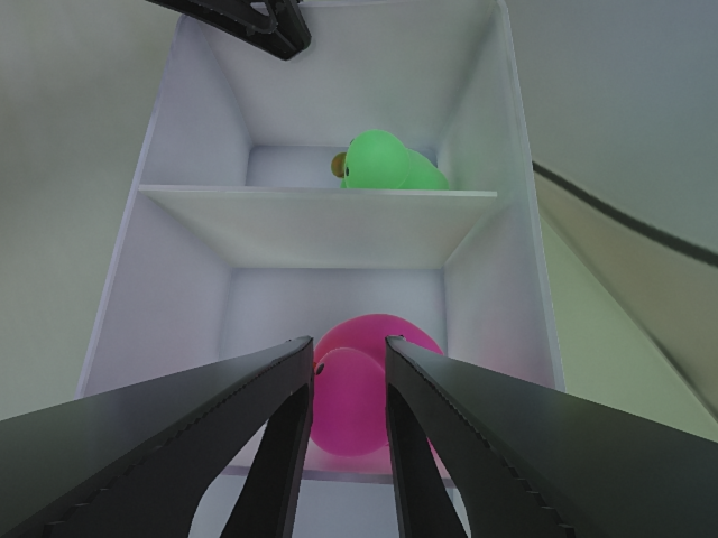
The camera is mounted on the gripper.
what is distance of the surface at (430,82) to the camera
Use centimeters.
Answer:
13.5
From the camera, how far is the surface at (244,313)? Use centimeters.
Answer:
14.9
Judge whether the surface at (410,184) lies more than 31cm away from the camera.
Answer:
no
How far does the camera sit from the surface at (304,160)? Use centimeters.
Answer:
17.5
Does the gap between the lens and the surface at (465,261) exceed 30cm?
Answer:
no
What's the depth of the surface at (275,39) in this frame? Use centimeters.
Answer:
11.7
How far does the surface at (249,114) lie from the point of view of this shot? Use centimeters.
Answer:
15.7
